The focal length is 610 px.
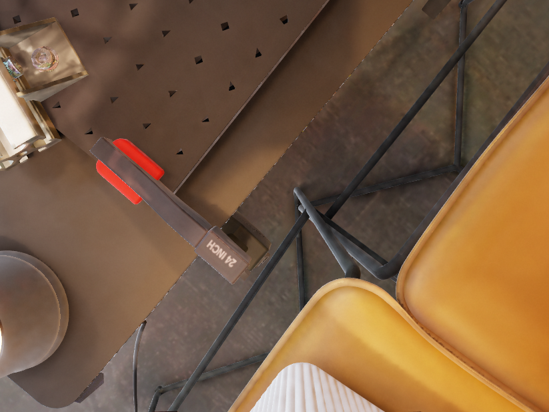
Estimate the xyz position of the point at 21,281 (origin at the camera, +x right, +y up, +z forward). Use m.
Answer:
(-0.147, -0.044, 0.347)

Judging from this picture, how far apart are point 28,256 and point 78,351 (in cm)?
6.9

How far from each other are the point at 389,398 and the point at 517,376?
80 mm

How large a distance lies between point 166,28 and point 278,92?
3.05 inches

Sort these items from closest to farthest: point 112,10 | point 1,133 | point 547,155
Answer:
point 1,133, point 112,10, point 547,155

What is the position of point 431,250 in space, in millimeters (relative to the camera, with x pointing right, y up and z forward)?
(101, -29, 391)

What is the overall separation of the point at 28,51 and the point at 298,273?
2.618ft

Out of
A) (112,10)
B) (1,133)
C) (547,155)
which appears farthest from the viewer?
(547,155)

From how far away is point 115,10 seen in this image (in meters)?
0.37

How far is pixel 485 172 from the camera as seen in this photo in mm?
406

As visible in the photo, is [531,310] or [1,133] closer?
[1,133]

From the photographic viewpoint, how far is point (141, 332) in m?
0.55

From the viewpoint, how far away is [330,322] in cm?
37.9

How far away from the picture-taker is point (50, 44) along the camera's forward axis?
0.36m

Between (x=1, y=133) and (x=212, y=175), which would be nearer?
(x=1, y=133)

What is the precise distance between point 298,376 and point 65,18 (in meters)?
0.25

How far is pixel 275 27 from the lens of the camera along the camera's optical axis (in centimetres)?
36.5

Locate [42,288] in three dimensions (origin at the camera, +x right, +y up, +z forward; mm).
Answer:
(-140, -50, 361)

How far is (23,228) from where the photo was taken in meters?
0.38

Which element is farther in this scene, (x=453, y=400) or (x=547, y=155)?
(x=547, y=155)

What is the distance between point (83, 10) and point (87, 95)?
50mm

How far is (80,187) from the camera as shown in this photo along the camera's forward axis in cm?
38.0

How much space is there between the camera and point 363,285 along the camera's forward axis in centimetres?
37.9
